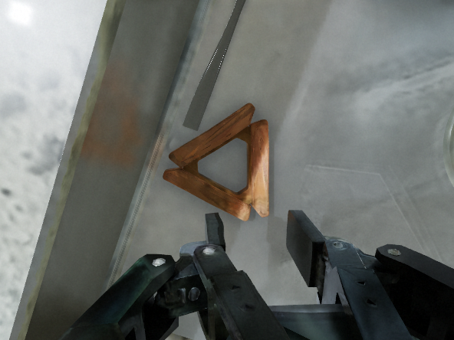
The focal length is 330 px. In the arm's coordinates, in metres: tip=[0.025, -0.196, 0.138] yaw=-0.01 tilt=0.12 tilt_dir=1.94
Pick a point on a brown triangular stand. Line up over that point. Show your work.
Brown triangular stand: at (256, 182)
Spot straight below the gripper: (236, 190)
Error right in the picture ≈ 0.015 m
Error up in the picture ≈ 0.008 m
Picture right, in the arm's axes = (cos(yaw), sin(yaw)) = (cos(-0.01), sin(-0.01)) = (1.000, -0.010)
Picture up, in the arm's axes = (-sin(yaw), cos(yaw)) = (0.010, 1.000)
Move = error right · picture right + error up · picture up = 0.015 · (1.000, -0.010) + 0.008 · (0.010, 1.000) = (0.015, 0.008) m
New position = tip + move = (0.025, -0.196) + (0.015, 0.008) = (0.040, -0.188) m
Length of the move = √(0.015² + 0.008²) = 0.017 m
Lined up to begin with (within 0.02 m)? 0.017 < 0.02, so yes
